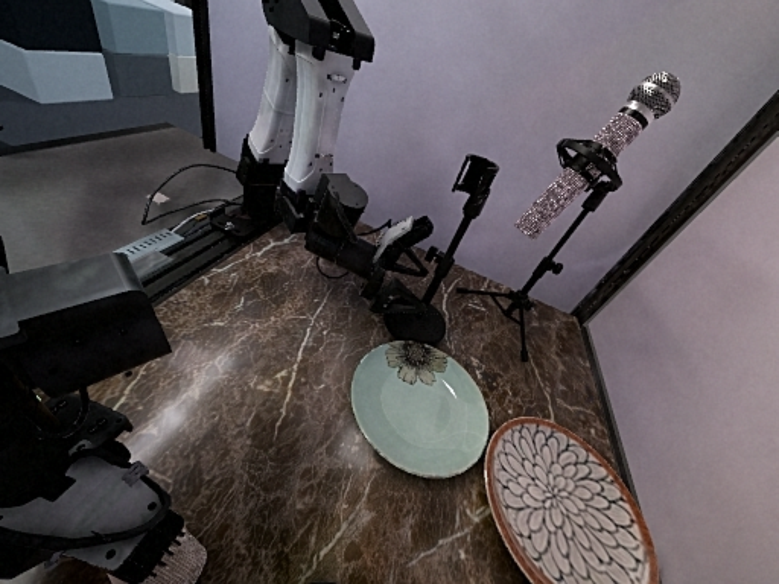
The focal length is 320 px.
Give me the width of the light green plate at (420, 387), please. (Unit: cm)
I'd put it at 19.6 cm.
